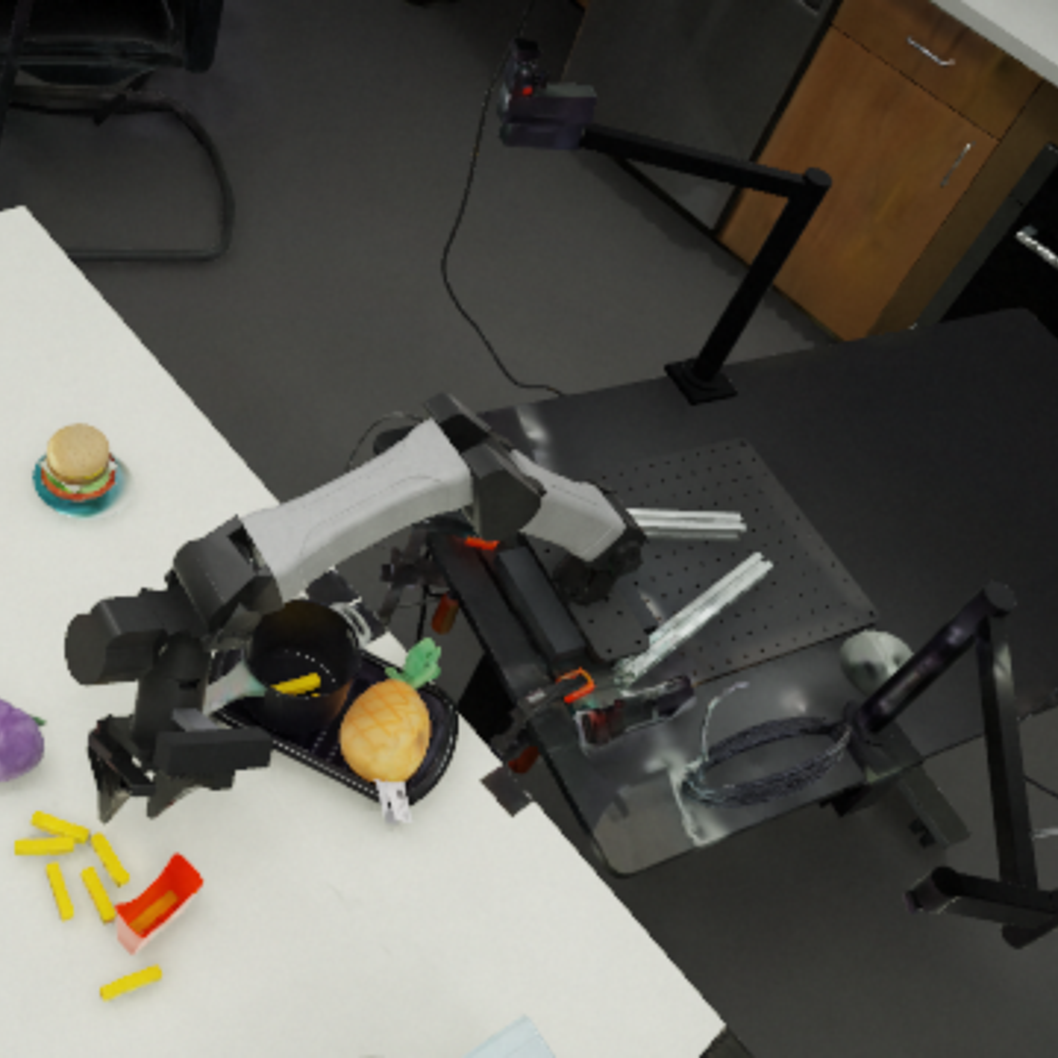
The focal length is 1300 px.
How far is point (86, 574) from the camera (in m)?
1.353
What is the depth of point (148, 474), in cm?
145.8
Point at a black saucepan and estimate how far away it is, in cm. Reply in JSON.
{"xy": [298, 633], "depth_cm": 132.5}
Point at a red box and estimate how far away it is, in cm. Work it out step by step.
Pixel: (183, 868)
Opposite edges: (117, 937), (193, 869)
Apparent size = √((193 - 117)² + (937 - 869)²) = 102 px
True size ≈ 8.3 cm
Depth = focal length · true size / apparent size = 1300 · 8.3 / 102 = 105.8 cm
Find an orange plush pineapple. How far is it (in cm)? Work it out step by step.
Pixel: (377, 718)
Opposite edges: (344, 720), (428, 734)
Apparent size = √((428 - 344)² + (734 - 720)²) = 85 px
True size ≈ 8.1 cm
Depth = focal length · true size / apparent size = 1300 · 8.1 / 85 = 123.9 cm
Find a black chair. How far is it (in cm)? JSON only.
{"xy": [113, 57], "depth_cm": 246.1}
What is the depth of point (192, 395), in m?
2.636
